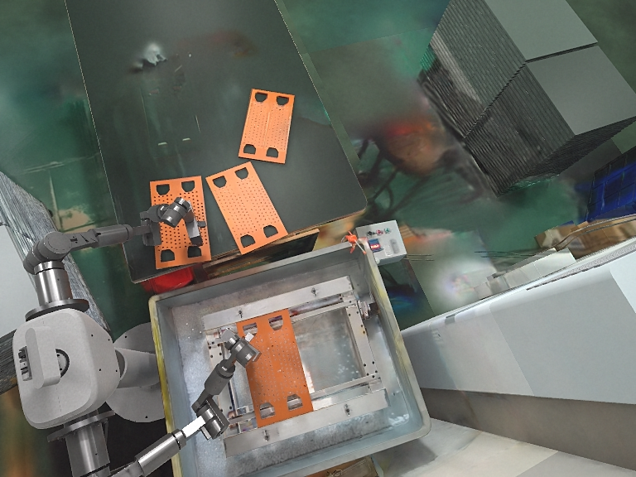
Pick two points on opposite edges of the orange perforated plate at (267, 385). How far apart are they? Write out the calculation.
Real size ≈ 44.4 cm
Edge pixels: (259, 316), (285, 418)
Size in pixels = √((285 − 259)² + (418 − 316)²) = 105 px
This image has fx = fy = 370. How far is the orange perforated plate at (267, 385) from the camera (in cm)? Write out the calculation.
Depth = focal length × real size ÷ size in pixels = 370 × 44.4 ÷ 105 = 156.5 cm
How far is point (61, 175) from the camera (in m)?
2.60
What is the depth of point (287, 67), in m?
2.18
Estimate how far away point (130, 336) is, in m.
2.04
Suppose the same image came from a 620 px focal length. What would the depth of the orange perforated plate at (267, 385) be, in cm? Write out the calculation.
Depth = focal length × real size ÷ size in pixels = 620 × 44.4 ÷ 105 = 262.2 cm
